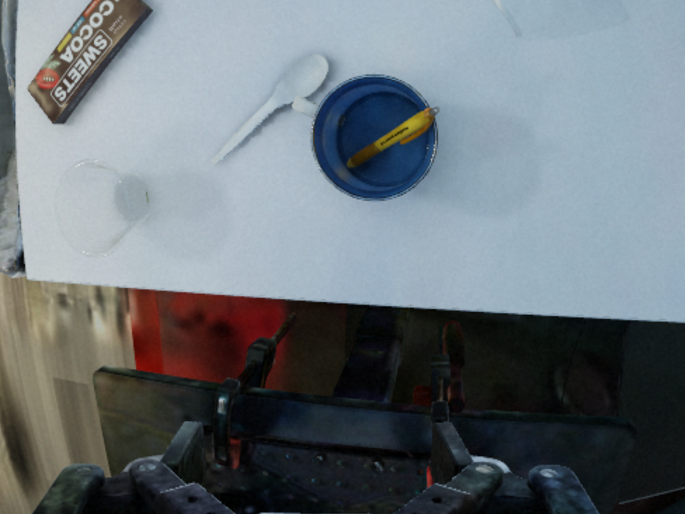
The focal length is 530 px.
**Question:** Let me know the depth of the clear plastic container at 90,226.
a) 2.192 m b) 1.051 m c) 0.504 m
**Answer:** c) 0.504 m

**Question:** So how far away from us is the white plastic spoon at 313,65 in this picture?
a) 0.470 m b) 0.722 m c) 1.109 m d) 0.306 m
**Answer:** a) 0.470 m

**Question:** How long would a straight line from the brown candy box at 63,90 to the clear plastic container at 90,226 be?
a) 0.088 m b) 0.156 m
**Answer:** b) 0.156 m

